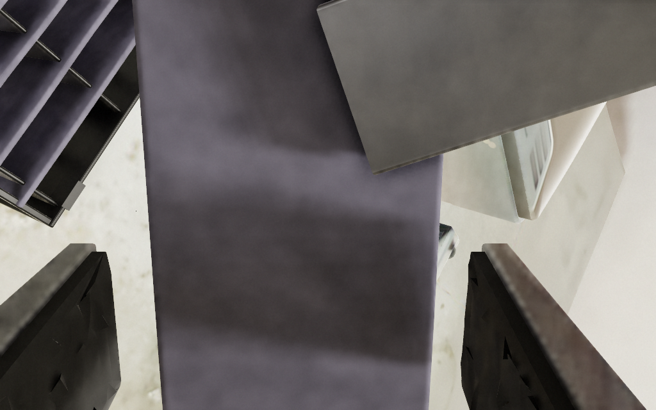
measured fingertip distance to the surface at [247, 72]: 0.039 metres
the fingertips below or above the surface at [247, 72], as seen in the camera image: below
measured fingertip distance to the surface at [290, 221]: 0.016 metres
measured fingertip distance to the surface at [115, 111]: 0.201 metres
